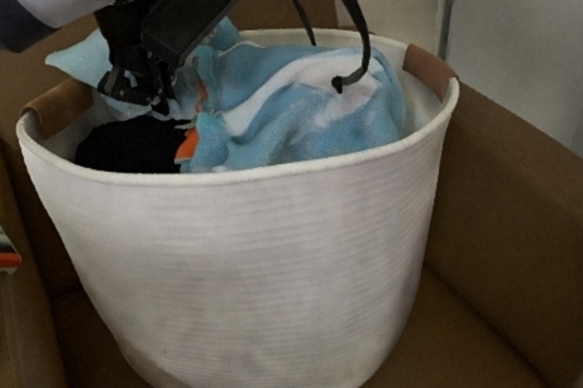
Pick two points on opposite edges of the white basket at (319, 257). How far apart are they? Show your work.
Physical span ≈ 33.9 cm
Edge pixels: (72, 261), (432, 209)
Span in the image = √((432 − 72)² + (261 − 209)²) = 364 px
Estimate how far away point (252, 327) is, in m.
0.454
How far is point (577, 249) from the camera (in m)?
0.522
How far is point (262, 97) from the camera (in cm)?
48.5
